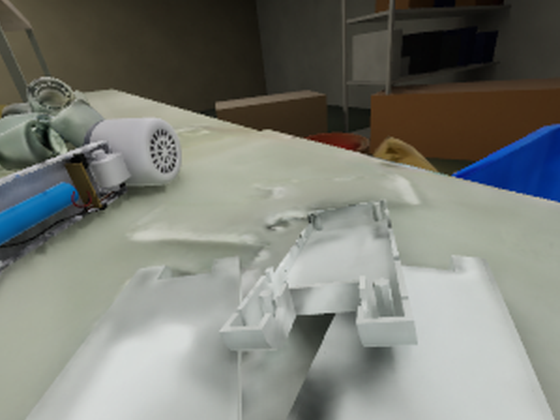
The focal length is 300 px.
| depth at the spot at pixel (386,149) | 1377mm |
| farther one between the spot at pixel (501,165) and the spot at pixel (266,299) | The spot at pixel (501,165) |
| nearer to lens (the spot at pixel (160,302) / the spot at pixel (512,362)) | The spot at pixel (512,362) |
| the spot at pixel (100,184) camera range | 221mm |
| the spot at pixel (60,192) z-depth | 185mm |
